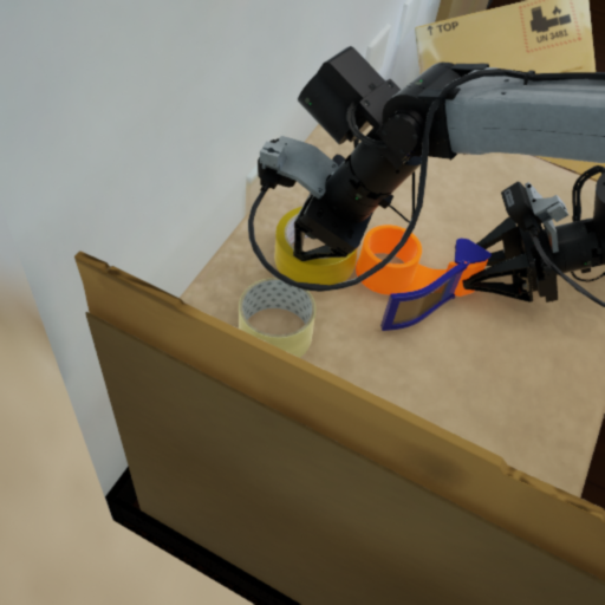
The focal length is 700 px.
Question: Calculate the distance from the flat cardboard sheets near 316,512 to the spot at 283,527.
Answer: A string stretched from the flat cardboard sheets near 316,512 to the spot at 283,527 would measure 0.096 m.

Question: Measure the spot at 392,429 to the spot at 187,518, straight line.
Answer: The direct distance between the spot at 392,429 and the spot at 187,518 works out to 0.498 m.

Question: Out of the spot at 273,388 and the flat cardboard sheets near 316,512, which is closer in?
Answer: For the spot at 273,388 versus the flat cardboard sheets near 316,512, closer to the camera is the spot at 273,388.

Question: Does the camera see the spot at 283,527 at a greater distance than the spot at 187,518?
Answer: no

Question: Any idea how far the spot at 373,56 is from the spot at 331,518?
Answer: The distance separating the spot at 373,56 and the spot at 331,518 is roughly 0.879 m.

Question: what depth is the spot at 331,518 at
Answer: The spot at 331,518 lies at roughly 0.688 m from the camera.

Question: Tell me whether the spot at 392,429 is closer to the camera than the spot at 468,20.
Answer: yes

Question: What's the distance to the spot at 373,56 from the camera position?
Answer: The camera is separated from the spot at 373,56 by 1.265 m.

